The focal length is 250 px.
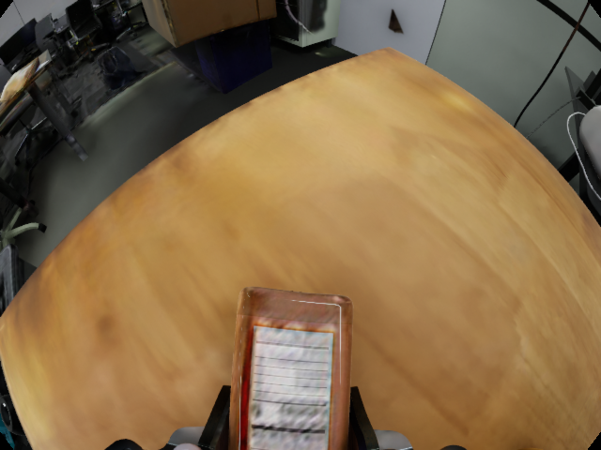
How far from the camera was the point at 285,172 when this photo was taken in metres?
0.169

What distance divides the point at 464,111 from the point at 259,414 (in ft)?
0.987

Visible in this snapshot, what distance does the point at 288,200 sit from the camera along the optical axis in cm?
15.9

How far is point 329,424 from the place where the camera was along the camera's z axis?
0.065 m

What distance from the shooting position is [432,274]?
0.445 ft

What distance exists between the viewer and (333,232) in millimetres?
148

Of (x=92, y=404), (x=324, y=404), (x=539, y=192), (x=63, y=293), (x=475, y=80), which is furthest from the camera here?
(x=475, y=80)

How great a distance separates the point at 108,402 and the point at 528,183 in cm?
37.9

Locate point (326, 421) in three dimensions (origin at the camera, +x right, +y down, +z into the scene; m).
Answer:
(0.009, 0.065, 0.065)

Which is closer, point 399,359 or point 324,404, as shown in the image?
point 324,404

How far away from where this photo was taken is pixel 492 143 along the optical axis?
0.621 feet

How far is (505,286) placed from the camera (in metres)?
0.129

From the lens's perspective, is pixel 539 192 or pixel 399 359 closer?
pixel 399 359

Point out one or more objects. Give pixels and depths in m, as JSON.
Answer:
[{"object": "spice jar", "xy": [270, 409], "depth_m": 0.067}]

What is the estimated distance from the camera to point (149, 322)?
0.123m

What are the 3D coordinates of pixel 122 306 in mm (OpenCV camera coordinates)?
(-113, 52, 126)

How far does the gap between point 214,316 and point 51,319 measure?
14.9cm

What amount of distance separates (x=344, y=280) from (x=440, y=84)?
259 mm
